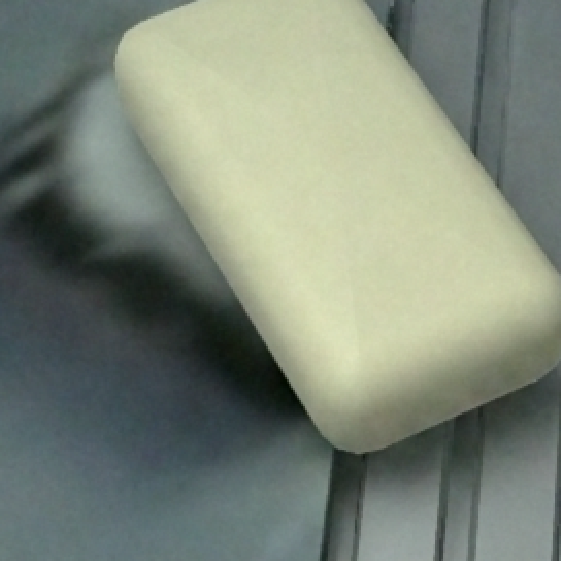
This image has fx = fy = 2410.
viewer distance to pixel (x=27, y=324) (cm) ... 64.5
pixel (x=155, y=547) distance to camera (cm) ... 60.2
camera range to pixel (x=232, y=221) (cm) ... 62.3
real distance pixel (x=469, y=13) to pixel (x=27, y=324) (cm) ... 17.6
